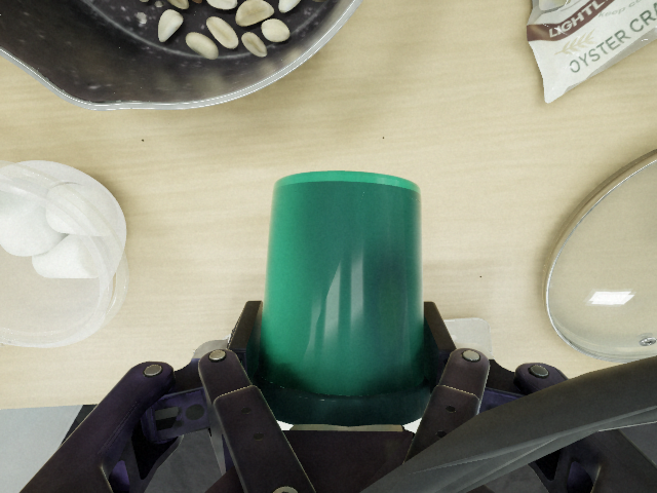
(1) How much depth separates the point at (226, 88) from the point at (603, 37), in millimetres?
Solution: 34
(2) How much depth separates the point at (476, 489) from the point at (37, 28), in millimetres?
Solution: 62
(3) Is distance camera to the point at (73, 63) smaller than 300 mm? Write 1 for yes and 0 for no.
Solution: 1
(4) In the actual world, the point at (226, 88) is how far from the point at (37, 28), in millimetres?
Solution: 74
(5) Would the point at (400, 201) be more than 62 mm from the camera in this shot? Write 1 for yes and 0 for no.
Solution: 1
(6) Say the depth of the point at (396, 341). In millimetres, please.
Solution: 134
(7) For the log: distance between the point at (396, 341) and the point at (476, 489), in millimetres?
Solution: 52
